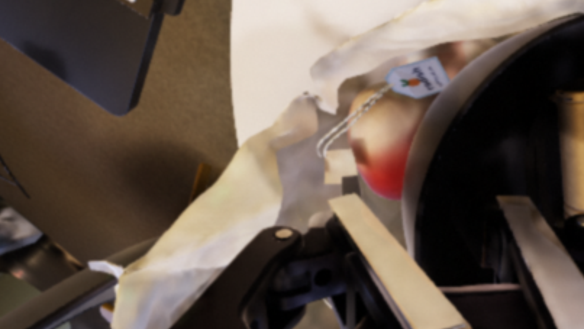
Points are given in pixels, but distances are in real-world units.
The distance separating pixel (528, 171) and pixel (180, 90) is roughly one thousand three hundred fifty-seven millimetres.
Of pixel (371, 257) and pixel (476, 235), the camera is closer to pixel (371, 257).
The distance between the lens and pixel (77, 5) is three hundred sixty-four millimetres.
The depth of pixel (149, 13) is two hundred sixty-three millimetres.
Of pixel (180, 90) and pixel (525, 92), the one with the larger depth is pixel (180, 90).
Between pixel (149, 13) and pixel (371, 257), the distance is two hundred thirty-six millimetres.
In this image, the depth of pixel (528, 171) is roughly two hundred four millimetres.
